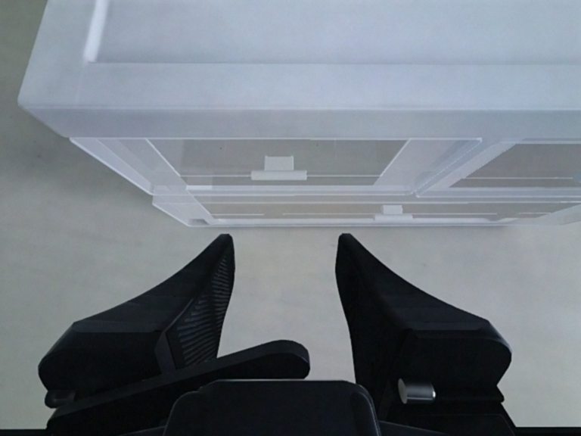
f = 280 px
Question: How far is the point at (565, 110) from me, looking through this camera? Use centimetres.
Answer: 9.5

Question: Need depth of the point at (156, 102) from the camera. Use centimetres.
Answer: 9.3

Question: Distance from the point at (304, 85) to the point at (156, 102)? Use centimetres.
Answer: 5.1

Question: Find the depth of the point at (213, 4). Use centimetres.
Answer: 10.8

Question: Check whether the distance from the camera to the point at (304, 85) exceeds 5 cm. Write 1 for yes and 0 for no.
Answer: 1

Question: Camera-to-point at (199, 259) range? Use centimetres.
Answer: 9.6

